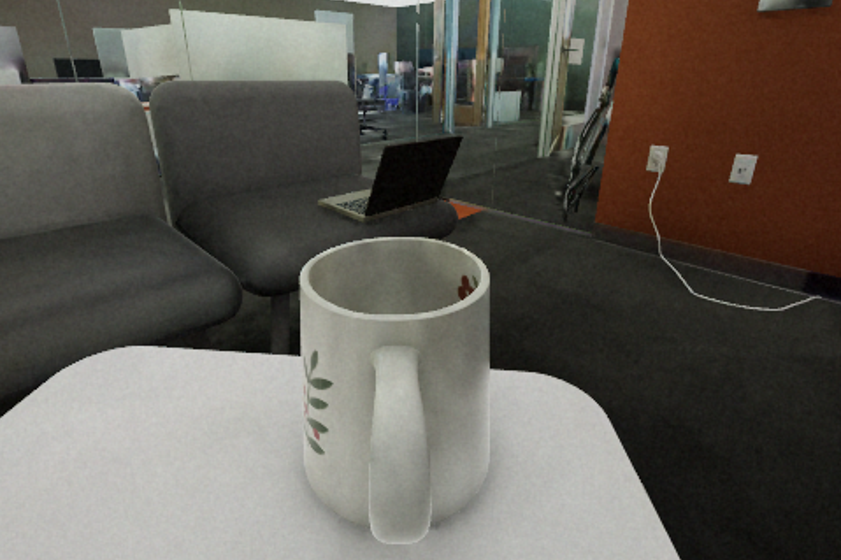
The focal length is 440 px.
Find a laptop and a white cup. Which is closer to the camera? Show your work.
Laptop: pixel (411, 181), depth ≈ 116.2 cm
White cup: pixel (385, 469), depth ≈ 13.2 cm
Comparison: 13.2 < 116.2
Closer to the camera: white cup
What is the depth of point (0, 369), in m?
0.63
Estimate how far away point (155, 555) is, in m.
0.18
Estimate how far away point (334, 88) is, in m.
1.58
